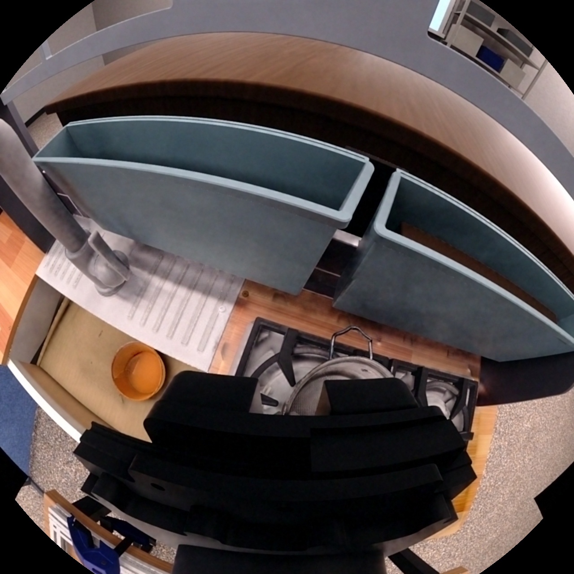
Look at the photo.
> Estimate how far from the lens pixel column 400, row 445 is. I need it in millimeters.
31
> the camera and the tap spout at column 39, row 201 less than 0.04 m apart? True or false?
false
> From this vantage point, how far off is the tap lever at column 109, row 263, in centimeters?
16.5
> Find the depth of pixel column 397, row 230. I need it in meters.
0.126
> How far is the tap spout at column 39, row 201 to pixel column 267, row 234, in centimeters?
17.9
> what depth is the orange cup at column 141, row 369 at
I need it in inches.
10.9
